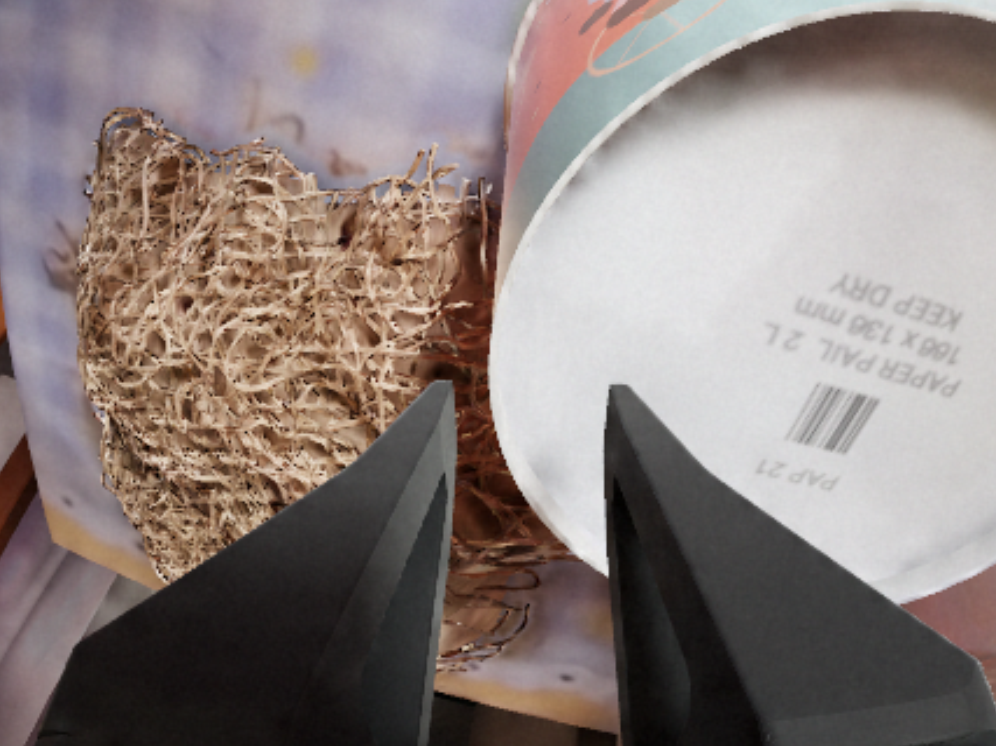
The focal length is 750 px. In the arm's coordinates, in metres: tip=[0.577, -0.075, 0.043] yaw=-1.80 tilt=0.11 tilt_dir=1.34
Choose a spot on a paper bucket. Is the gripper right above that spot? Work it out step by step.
Paper bucket: pixel (990, 234)
Going straight down, the gripper lands at: (540, 356)
Offset right in the image ≈ 0.074 m
Offset up in the image ≈ 0.030 m
Image right, in the arm's axes = (cos(yaw), sin(yaw)) = (cos(-1.80), sin(-1.80)) = (-0.227, -0.974)
Image up, in the arm's axes = (-sin(yaw), cos(yaw)) = (0.974, -0.227)
Move = offset right · image right + offset up · image up = 0.074 · (-0.227, -0.974) + 0.030 · (0.974, -0.227) = (0.012, -0.079) m
Target = tip + move = (0.577, -0.075) + (0.012, -0.079) = (0.589, -0.154) m
Length of the move = √(0.012² + (-0.079)²) = 0.080 m
Lined up (within 0.02 m)? 0.080 ≥ 0.02, so no
